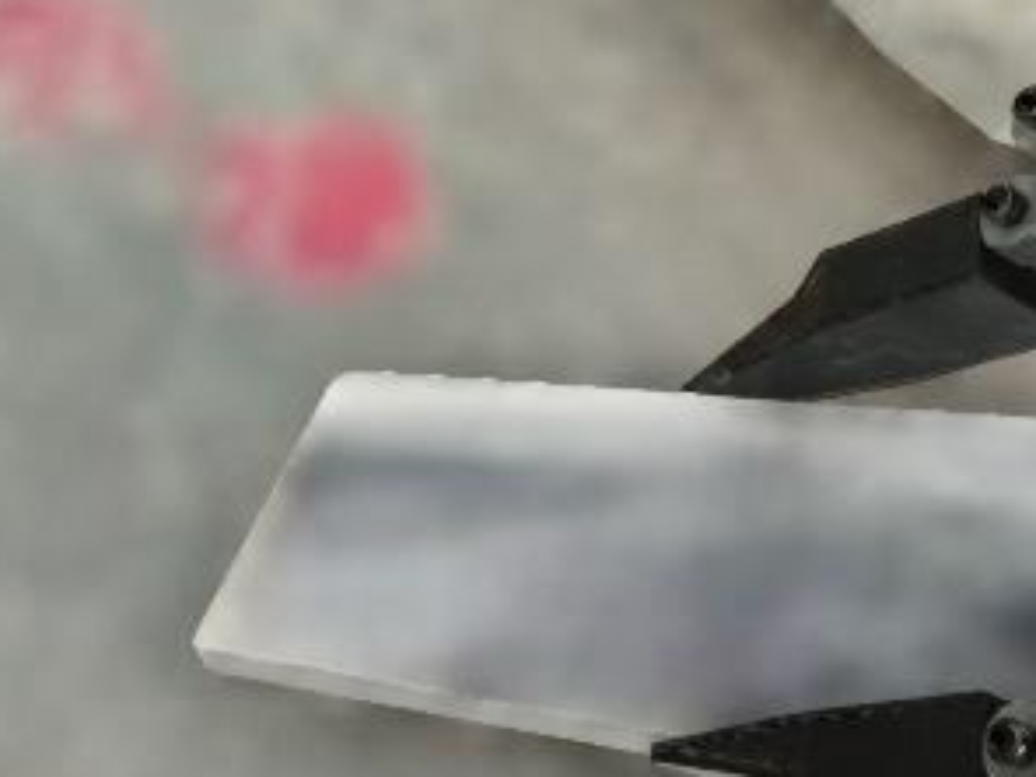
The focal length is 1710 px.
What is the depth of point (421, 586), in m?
0.24
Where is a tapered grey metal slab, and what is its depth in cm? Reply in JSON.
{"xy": [603, 505], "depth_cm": 24.4}
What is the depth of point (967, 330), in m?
0.22
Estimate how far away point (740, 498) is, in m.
0.24
